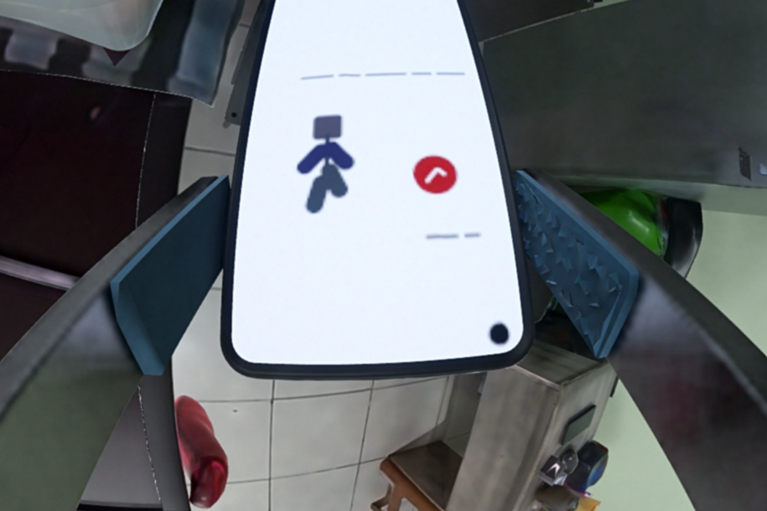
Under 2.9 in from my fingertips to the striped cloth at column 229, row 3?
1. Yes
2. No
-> 2. No
